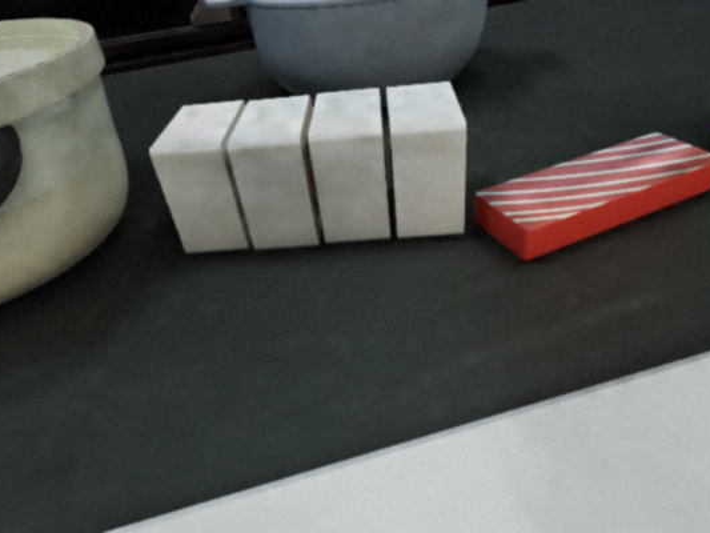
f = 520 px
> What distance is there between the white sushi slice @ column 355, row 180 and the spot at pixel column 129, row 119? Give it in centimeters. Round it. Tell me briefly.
Around 19 centimetres.
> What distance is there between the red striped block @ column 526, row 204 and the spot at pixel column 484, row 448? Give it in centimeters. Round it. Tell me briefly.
Around 8 centimetres.
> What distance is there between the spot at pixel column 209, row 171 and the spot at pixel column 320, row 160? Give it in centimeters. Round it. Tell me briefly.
Around 3 centimetres.
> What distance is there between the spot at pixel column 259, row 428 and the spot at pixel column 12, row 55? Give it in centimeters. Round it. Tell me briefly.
Around 18 centimetres.
